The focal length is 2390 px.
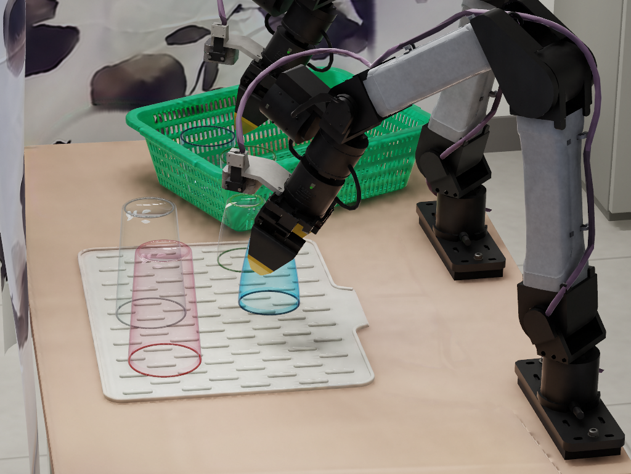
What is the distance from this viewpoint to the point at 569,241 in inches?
100.85

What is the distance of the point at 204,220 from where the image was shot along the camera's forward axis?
3142 mm

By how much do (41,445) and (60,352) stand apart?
134.0 centimetres

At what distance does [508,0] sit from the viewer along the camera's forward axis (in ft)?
9.43

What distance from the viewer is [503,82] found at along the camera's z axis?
250.6cm

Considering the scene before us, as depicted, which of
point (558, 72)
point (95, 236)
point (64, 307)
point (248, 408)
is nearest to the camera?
point (558, 72)

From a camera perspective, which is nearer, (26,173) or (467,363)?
(467,363)

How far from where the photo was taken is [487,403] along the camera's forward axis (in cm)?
268.8

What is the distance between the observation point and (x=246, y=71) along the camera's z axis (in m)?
3.08

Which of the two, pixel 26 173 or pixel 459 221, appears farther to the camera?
pixel 26 173

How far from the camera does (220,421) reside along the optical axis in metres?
2.64

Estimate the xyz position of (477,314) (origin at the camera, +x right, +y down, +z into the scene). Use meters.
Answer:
(0.197, 0.094, 2.896)

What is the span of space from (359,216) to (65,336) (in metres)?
0.51

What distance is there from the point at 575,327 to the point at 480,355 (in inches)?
8.77

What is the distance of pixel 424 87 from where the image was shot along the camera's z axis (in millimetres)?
2600

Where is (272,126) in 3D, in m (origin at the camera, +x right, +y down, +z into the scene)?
(-0.061, -0.154, 3.344)

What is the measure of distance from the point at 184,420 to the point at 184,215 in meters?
0.56
